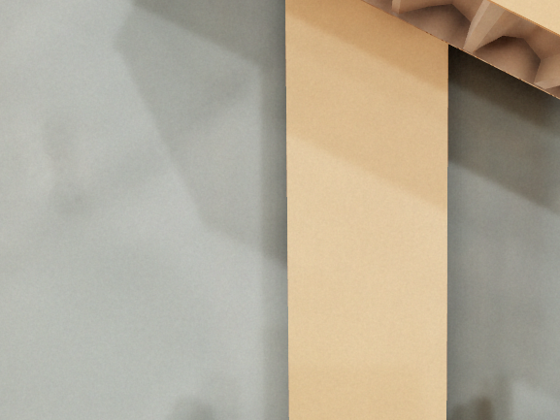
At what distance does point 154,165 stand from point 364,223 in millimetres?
49

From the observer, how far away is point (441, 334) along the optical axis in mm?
102

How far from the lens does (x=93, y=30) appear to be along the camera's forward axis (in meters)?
0.131

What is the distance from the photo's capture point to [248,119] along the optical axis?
0.424ft

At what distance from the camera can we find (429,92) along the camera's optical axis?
0.100 m

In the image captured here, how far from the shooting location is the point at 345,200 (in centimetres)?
10.2

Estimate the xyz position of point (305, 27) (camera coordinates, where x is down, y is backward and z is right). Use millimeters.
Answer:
(-29, -102, 4)

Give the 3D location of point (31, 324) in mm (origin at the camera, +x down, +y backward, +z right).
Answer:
(23, -135, -50)

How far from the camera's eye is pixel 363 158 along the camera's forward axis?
0.334 ft

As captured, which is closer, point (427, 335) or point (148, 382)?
point (427, 335)

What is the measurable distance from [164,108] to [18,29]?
0.033 metres

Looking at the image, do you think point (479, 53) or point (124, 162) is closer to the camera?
point (479, 53)

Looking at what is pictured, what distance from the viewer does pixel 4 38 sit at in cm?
13.3

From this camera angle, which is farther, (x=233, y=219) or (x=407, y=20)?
(x=233, y=219)

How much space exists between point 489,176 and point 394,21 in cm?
4.1

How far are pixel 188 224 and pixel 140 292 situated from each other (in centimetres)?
1.7

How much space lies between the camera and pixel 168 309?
133 mm
